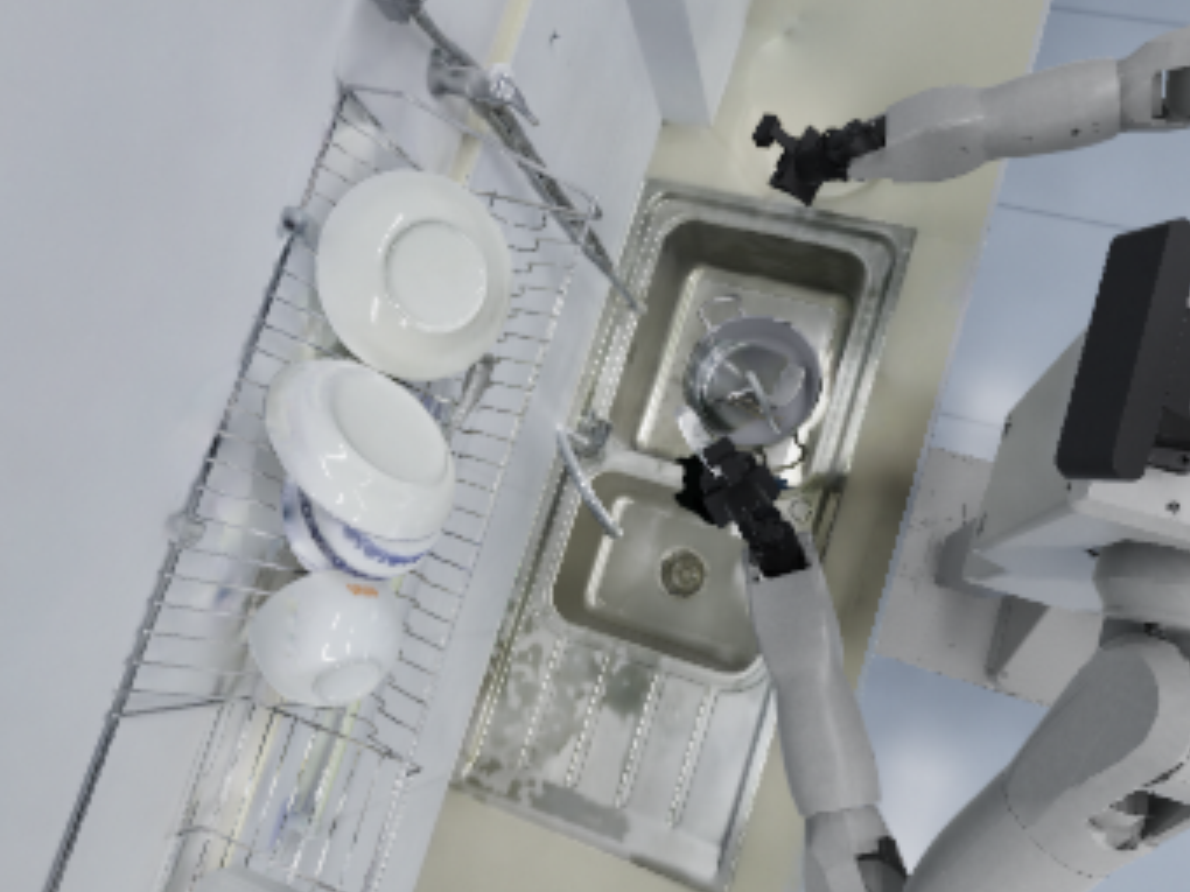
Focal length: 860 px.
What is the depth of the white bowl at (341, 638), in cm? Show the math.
Real size: about 13.3 cm
Edge pixels: (249, 638), (402, 638)
Size in the image = 402 - 249 = 153 px
Depth = focal length * real size / size in the image = 860 * 13.3 / 153 = 74.8 cm
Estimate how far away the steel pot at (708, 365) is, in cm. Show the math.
Real size: about 26.6 cm
Edge pixels: (691, 349), (811, 413)
Size in the image = sqrt((811 - 691)^2 + (413 - 349)^2) = 136 px
Depth = focal length * real size / size in the image = 860 * 26.6 / 136 = 168.2 cm
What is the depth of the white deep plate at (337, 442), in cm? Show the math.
Real size: about 20.1 cm
Edge pixels: (282, 367), (442, 527)
Size in the image = sqrt((442 - 282)^2 + (527 - 367)^2) = 226 px
Depth = focal length * real size / size in the image = 860 * 20.1 / 226 = 76.5 cm
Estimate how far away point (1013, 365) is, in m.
2.256
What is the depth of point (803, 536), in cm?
109.3
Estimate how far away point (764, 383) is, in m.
1.727
